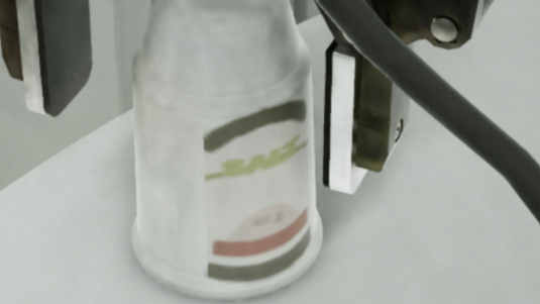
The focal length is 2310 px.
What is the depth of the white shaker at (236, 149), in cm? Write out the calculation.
Actual size ≈ 3.9 cm
Edges: (135, 149), (313, 149)
Size in pixels = 313 − 135 = 178 px
Depth = focal length × actual size / size in pixels = 2310 × 3.9 / 178 = 50.6 cm
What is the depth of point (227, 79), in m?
0.486
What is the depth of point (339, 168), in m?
0.490
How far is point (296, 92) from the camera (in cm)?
49.5
